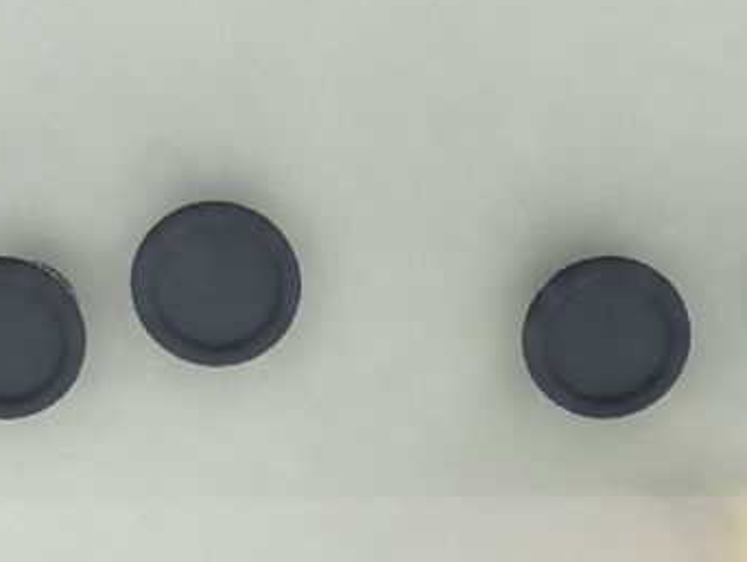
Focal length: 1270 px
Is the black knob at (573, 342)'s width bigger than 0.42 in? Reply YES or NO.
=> YES
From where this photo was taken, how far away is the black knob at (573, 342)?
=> approx. 19 cm
